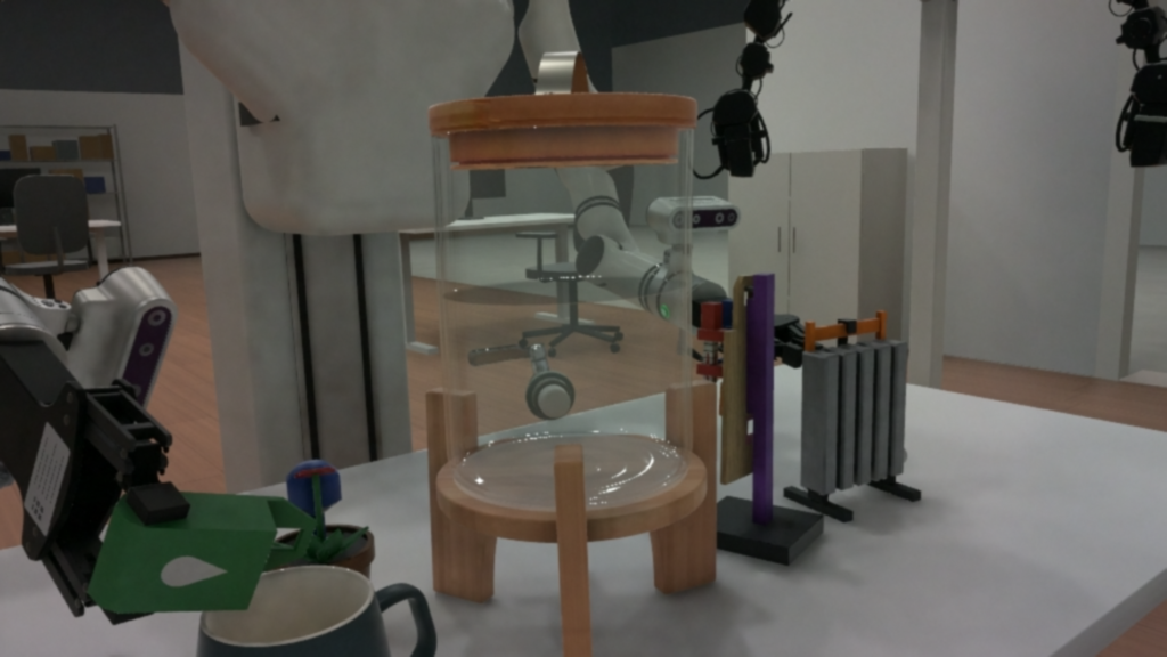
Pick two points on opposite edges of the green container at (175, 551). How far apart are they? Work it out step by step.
True span: about 9.2 cm
Endpoints: (99, 554), (306, 548)
Apparent span = sqrt((306 - 99)^2 + (554 - 548)^2) = 207 px
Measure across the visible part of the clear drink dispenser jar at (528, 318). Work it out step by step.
True span: about 14.1 cm
Endpoints: (439, 318), (691, 318)
Apparent span = 691 - 439 = 252 px
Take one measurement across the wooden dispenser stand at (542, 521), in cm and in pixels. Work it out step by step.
True span: about 19.3 cm
Endpoints: (431, 525), (716, 515)
Apparent span = sqrt((716 - 431)^2 + (525 - 515)^2) = 285 px
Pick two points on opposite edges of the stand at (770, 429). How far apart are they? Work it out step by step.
True span: about 20.8 cm
Endpoints: (770, 272), (770, 562)
Apparent span = 562 - 272 = 290 px
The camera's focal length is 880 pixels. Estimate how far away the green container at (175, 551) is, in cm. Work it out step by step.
Depth = focal length * true span / apparent span = 880 * 9.2 / 207 = 39.1 cm
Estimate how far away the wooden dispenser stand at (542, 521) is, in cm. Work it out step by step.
Depth = focal length * true span / apparent span = 880 * 19.3 / 285 = 59.6 cm
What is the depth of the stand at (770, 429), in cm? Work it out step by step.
Depth = focal length * true span / apparent span = 880 * 20.8 / 290 = 63.1 cm
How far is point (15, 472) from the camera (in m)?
0.407
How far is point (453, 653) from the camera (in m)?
0.526
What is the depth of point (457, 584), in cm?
59.0
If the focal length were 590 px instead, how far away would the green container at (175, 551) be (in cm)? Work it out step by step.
Depth = focal length * true span / apparent span = 590 * 9.2 / 207 = 26.2 cm
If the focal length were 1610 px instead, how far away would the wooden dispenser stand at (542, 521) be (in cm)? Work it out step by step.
Depth = focal length * true span / apparent span = 1610 * 19.3 / 285 = 109.0 cm
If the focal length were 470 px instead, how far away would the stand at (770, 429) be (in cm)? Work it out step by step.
Depth = focal length * true span / apparent span = 470 * 20.8 / 290 = 33.7 cm
